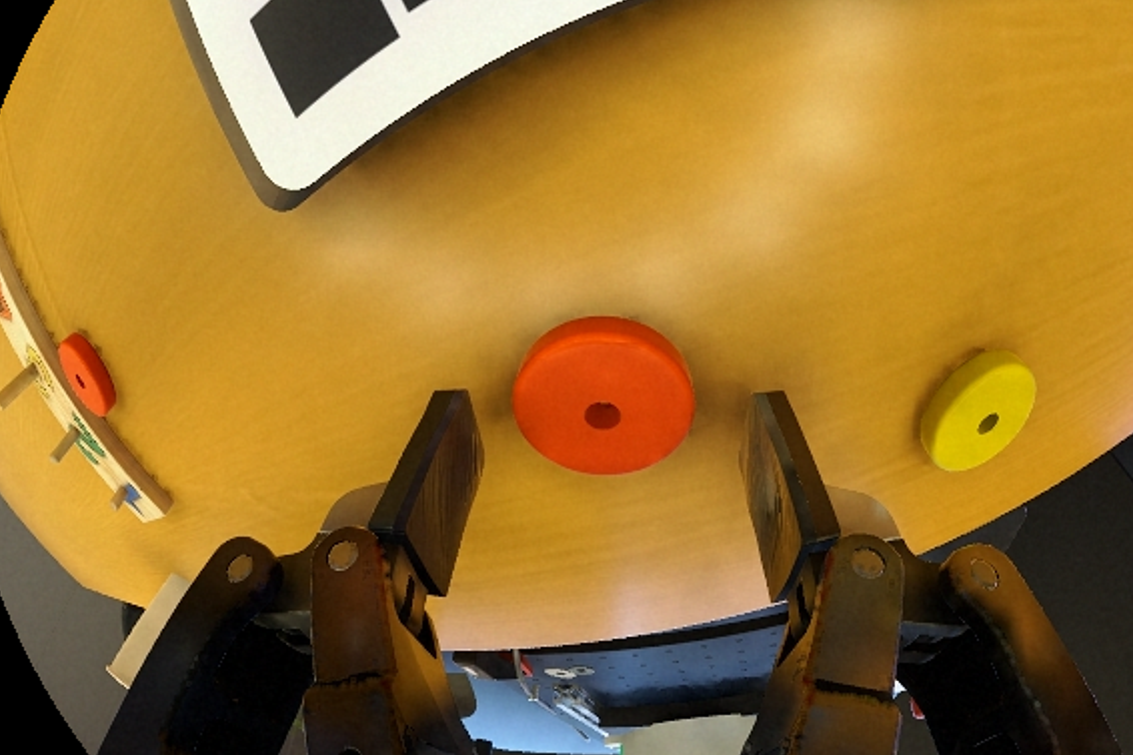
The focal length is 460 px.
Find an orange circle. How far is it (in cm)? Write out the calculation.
Location: (593, 381)
Edge pixels: (512, 395), (694, 395)
Span in pixels = 694 - 512 = 182 px
Actual span ≈ 3.6 cm
Distance = focal length · actual span / span in pixels = 460 · 3.6 / 182 = 9.1 cm
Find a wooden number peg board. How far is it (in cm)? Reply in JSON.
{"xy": [143, 493], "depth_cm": 12.6}
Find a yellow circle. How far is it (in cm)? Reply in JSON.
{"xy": [951, 439], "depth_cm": 10.0}
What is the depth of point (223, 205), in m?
0.07
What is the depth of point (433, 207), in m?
0.08
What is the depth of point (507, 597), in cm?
15.8
